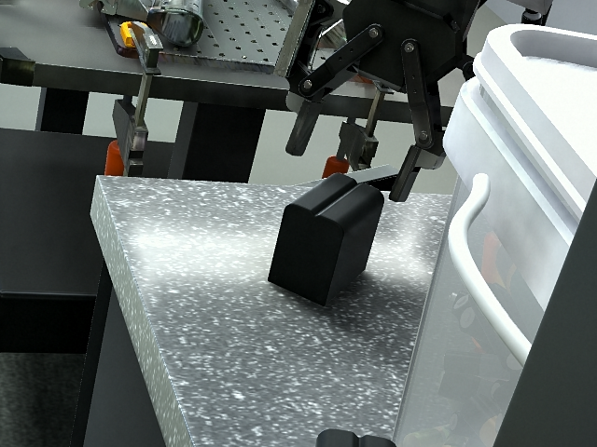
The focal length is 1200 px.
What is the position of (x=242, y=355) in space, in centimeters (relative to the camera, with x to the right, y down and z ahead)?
(-3.3, 7.7, 69.7)

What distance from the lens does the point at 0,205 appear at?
6.333 feet

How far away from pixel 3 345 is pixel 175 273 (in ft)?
3.524

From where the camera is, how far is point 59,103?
7.524ft

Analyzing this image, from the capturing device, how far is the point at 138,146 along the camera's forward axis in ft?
4.005

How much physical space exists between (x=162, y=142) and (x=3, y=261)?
563 mm

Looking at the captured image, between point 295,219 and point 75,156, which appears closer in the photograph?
point 295,219

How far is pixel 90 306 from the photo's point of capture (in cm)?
177.2

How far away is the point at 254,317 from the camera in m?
0.735

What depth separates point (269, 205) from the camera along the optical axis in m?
0.870

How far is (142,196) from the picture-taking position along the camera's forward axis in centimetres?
83.9

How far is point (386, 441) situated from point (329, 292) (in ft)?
0.716

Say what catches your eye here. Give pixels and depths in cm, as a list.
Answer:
- black battery block (308, 269): 75.6 cm

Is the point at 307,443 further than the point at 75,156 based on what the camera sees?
No

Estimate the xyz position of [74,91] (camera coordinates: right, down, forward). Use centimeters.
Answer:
(-42.9, -25.3, 229.0)

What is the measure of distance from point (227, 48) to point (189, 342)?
0.666 m

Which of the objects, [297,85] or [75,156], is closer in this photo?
[297,85]

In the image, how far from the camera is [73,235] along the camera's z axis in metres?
1.904
